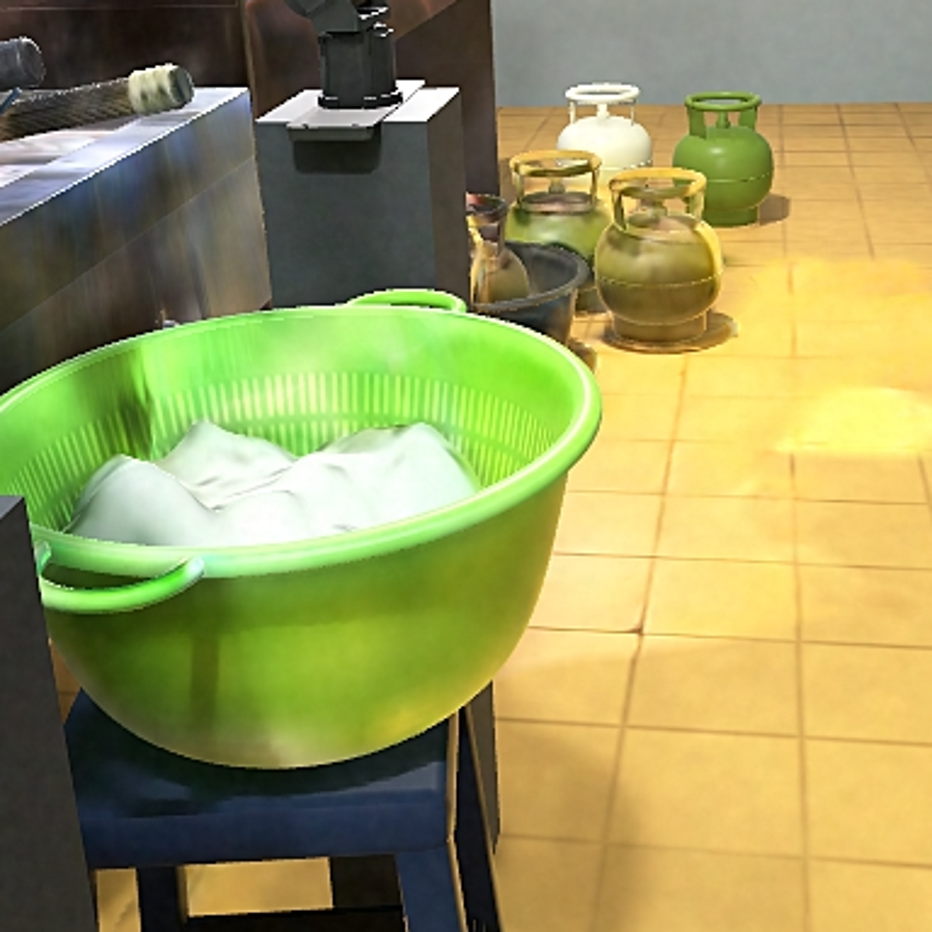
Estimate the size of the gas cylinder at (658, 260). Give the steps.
Physical size ≈ 36.7 cm
Endpoints: (658, 167), (658, 344)
Apparent size = 344 − 167 = 177 px
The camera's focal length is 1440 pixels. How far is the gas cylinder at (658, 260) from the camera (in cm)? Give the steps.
Depth = focal length × physical size ÷ apparent size = 1440 × 36.7 ÷ 177 = 298.6 cm
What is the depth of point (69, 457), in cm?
90.7
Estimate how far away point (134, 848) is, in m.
0.784
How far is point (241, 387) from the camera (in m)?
0.995
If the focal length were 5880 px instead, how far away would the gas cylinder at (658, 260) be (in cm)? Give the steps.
Depth = focal length × physical size ÷ apparent size = 5880 × 36.7 ÷ 177 = 1219.2 cm
